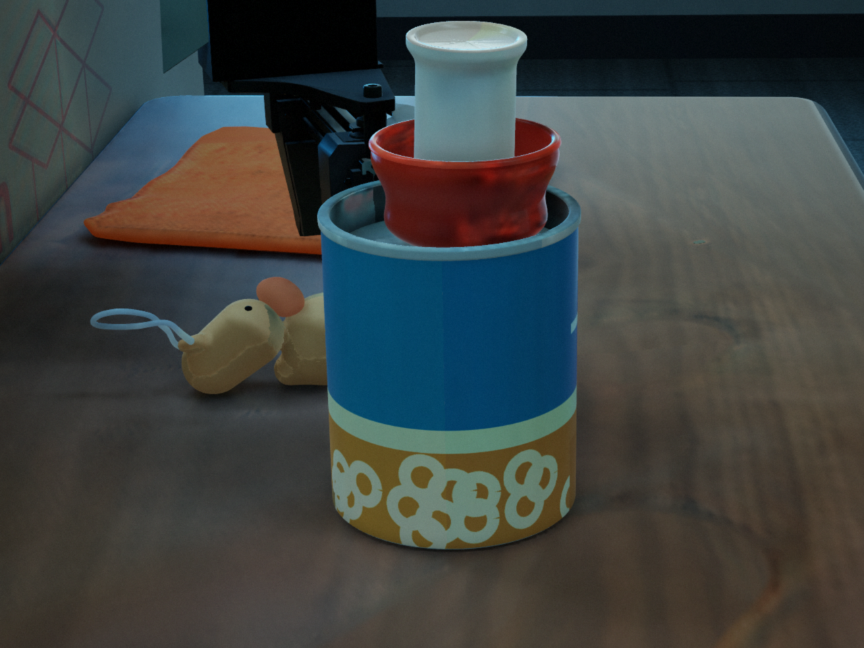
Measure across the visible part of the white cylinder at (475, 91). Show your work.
True size ≈ 2.4 cm
Edge pixels: (415, 91), (516, 91)
Size in pixels = 516 − 415 = 101 px
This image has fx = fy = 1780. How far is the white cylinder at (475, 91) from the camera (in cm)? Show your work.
Distance from the camera = focal length × true size ÷ size in pixels = 1780 × 2.4 ÷ 101 = 42.3 cm
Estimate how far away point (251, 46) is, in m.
0.498
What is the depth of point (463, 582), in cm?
42.5
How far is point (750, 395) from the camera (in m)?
0.527
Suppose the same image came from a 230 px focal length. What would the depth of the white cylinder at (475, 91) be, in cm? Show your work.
Distance from the camera = focal length × true size ÷ size in pixels = 230 × 2.4 ÷ 101 = 5.5 cm
